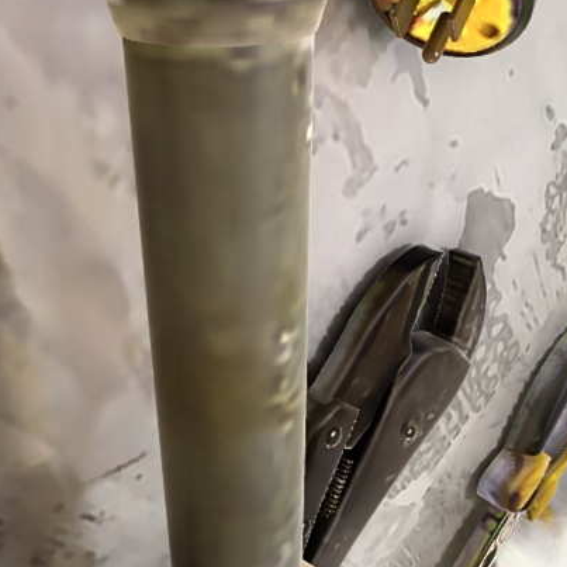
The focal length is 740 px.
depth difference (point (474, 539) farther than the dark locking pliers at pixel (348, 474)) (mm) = 98
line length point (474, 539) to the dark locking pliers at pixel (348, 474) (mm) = 128
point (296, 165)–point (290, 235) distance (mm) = 8
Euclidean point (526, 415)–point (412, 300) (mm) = 135
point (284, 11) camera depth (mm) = 70
